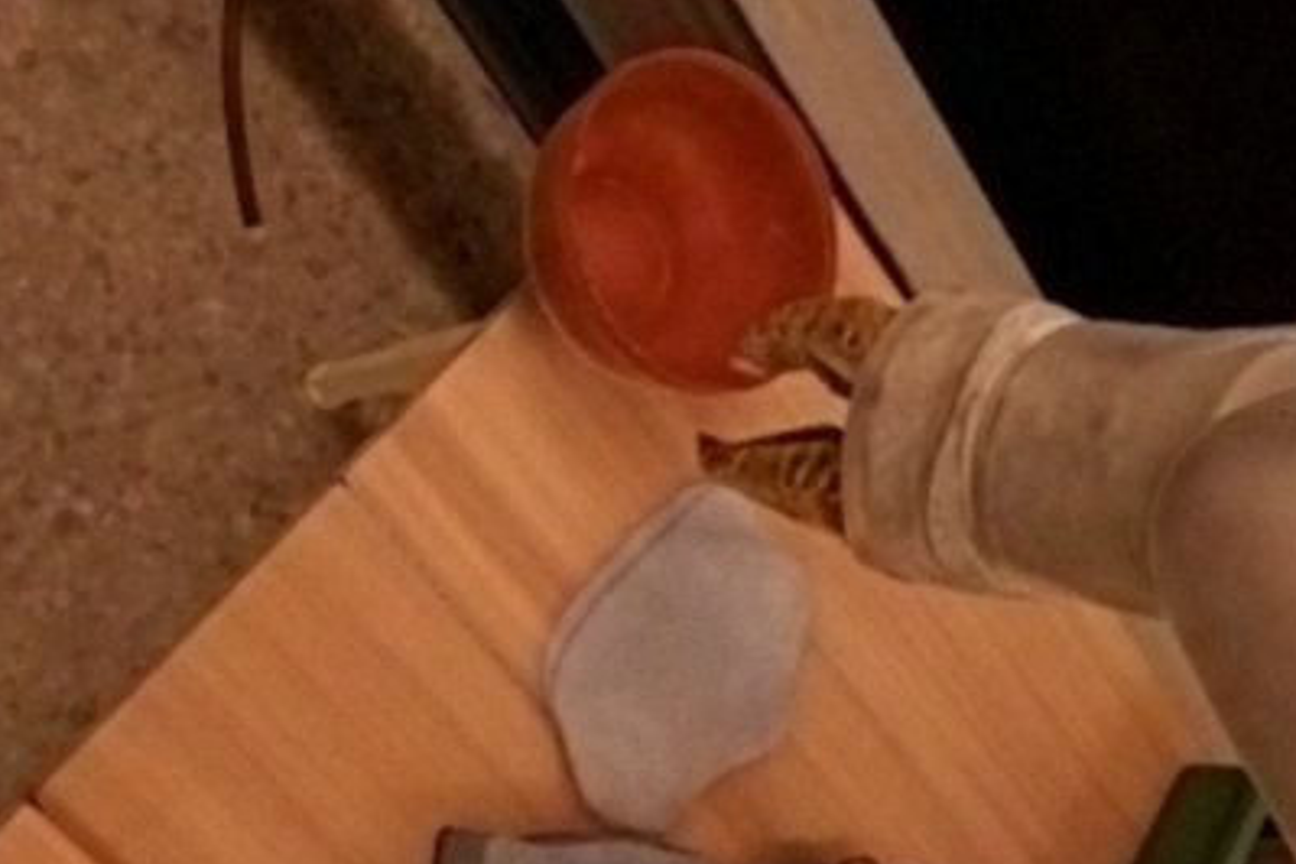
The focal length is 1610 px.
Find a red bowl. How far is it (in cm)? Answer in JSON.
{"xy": [667, 228], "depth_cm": 73.4}
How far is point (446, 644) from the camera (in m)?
0.648
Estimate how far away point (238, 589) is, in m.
0.596
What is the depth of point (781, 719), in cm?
74.4
